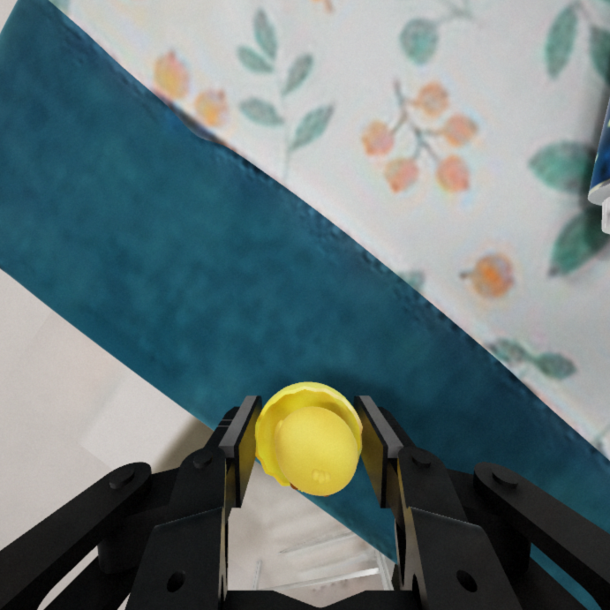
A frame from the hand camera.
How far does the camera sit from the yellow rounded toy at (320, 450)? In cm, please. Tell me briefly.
It's about 7.1cm away.
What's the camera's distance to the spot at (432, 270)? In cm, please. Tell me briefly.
Its depth is about 13.4cm.
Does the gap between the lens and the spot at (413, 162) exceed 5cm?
Yes
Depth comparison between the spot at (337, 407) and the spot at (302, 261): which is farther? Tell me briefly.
The spot at (302, 261).
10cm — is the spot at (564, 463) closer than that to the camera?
No
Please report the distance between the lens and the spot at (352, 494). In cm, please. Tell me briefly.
14.2cm or so.
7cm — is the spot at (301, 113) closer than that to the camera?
No
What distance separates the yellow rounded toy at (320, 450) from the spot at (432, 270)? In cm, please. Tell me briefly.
Around 12.0cm, point to point.
